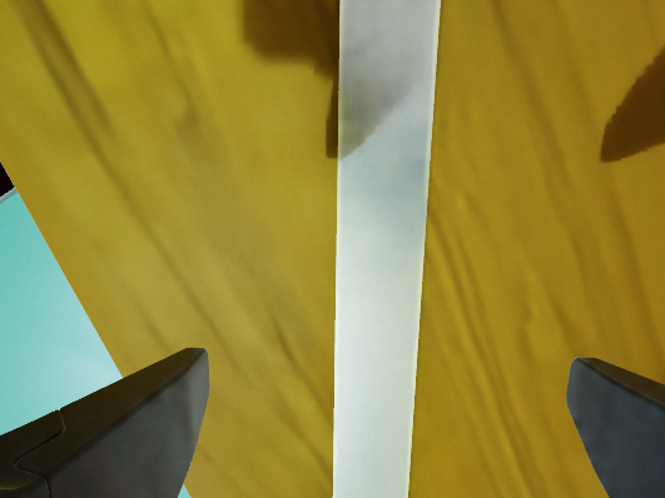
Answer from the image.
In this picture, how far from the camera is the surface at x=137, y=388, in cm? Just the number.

8.2

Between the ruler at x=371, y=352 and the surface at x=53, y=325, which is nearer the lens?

ruler at x=371, y=352

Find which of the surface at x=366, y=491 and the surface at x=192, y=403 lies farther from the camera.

surface at x=366, y=491

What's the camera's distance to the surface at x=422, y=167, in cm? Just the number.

15.3

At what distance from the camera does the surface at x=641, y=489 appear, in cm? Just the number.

8.4

